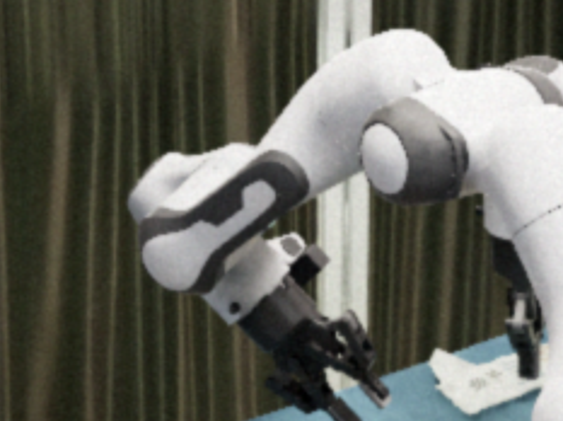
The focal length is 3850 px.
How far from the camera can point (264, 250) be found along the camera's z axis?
13.235 feet

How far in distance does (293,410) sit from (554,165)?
2.637ft

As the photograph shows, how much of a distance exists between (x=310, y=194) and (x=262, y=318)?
0.270 metres

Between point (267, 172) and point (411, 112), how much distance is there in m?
0.242

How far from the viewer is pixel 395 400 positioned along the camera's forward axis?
4272 mm

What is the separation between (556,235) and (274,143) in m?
0.379

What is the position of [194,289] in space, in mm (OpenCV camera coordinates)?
(-88, 80, 3912)

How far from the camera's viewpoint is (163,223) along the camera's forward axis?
153.15 inches

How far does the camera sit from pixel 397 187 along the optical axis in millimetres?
3596

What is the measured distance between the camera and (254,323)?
4030mm

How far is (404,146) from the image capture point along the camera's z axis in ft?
11.735

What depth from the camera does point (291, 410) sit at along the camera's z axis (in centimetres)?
425.3

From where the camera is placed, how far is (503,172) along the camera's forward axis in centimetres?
355.2

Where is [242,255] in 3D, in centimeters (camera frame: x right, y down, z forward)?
(-4.0, 4.6, 395.1)

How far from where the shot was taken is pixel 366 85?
369.0 centimetres

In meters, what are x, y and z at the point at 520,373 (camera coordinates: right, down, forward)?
(0.250, 0.170, 4.025)
